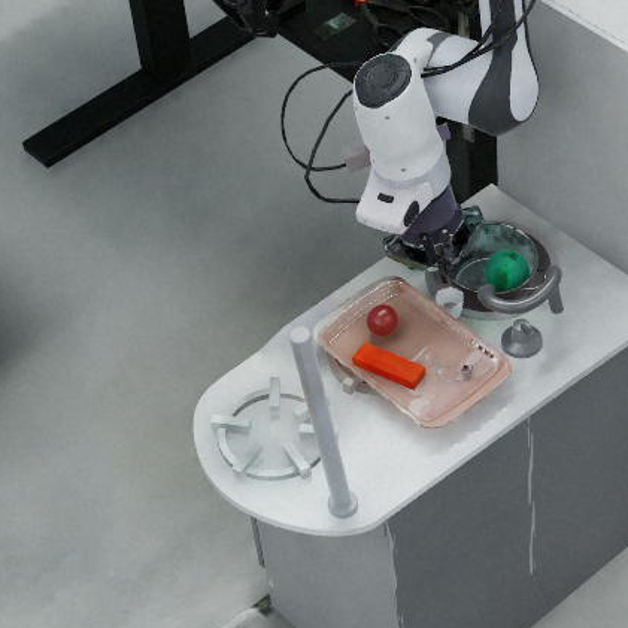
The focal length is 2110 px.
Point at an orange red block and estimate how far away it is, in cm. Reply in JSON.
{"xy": [391, 363], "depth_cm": 254.7}
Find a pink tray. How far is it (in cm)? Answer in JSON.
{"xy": [434, 333], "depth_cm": 259.3}
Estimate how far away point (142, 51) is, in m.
3.637
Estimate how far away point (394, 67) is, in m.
2.404
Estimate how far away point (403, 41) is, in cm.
248.2
